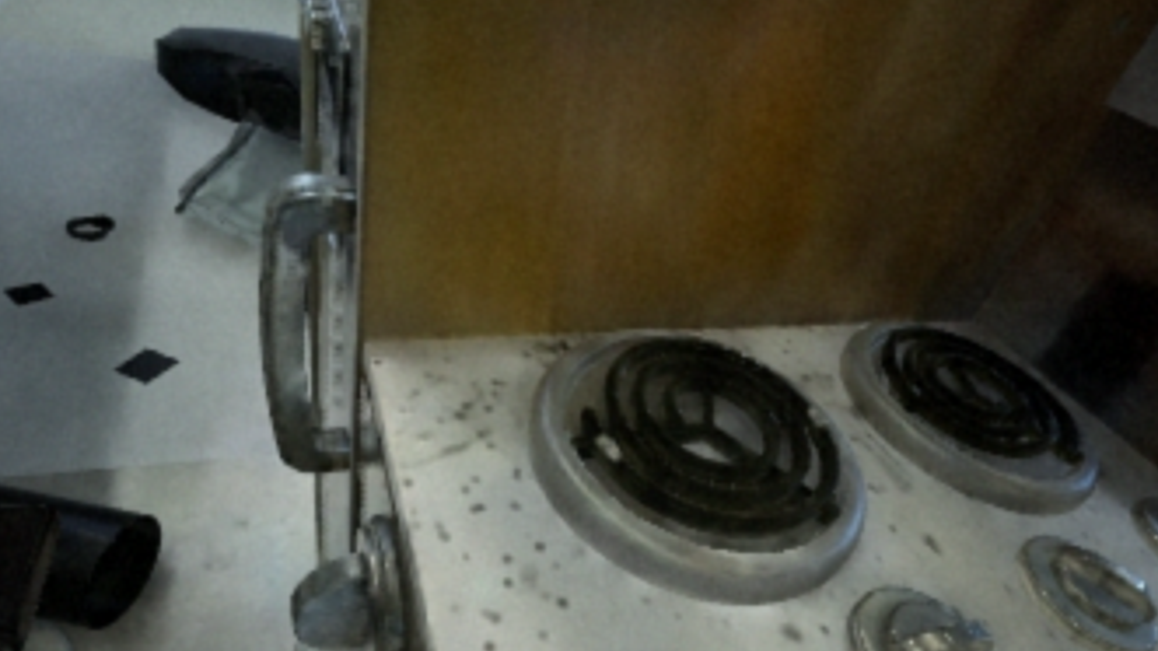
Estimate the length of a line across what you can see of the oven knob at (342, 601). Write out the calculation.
True span ≈ 3.1 cm
Edge pixels: (290, 605), (384, 599)
Apparent span = √((384 - 290)² + (605 - 599)²) = 94 px
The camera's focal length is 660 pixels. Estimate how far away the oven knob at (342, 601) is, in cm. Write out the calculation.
Distance from the camera = focal length · true span / apparent span = 660 · 3.1 / 94 = 21.8 cm
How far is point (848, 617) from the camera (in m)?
0.216
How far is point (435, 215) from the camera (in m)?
0.232
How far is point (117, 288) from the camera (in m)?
1.016
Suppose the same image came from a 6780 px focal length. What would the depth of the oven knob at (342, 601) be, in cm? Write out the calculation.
Distance from the camera = focal length · true span / apparent span = 6780 · 3.1 / 94 = 223.6 cm
